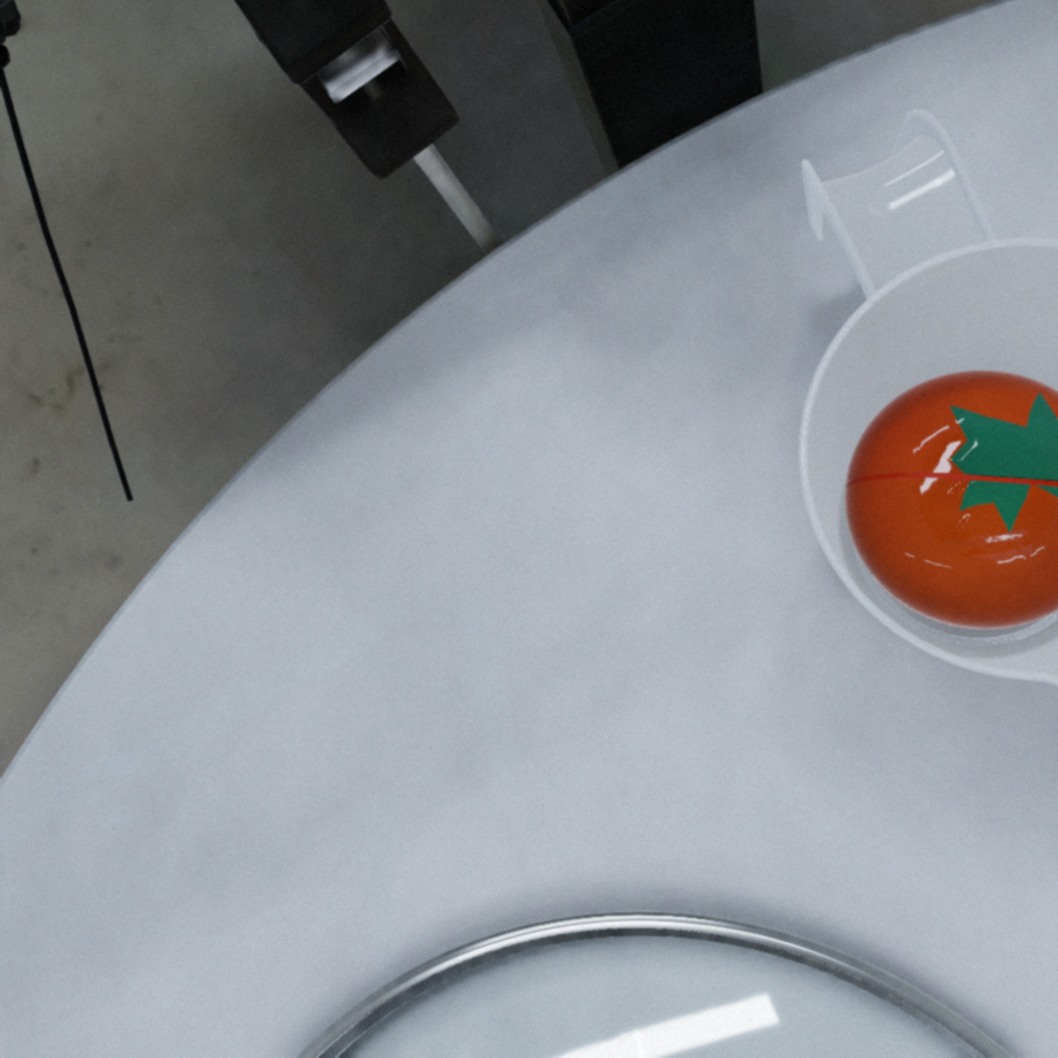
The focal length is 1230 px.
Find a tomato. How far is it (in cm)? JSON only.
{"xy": [959, 475], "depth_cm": 26.2}
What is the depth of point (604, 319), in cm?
33.7
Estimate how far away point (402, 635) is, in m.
0.329
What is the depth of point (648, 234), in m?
0.339
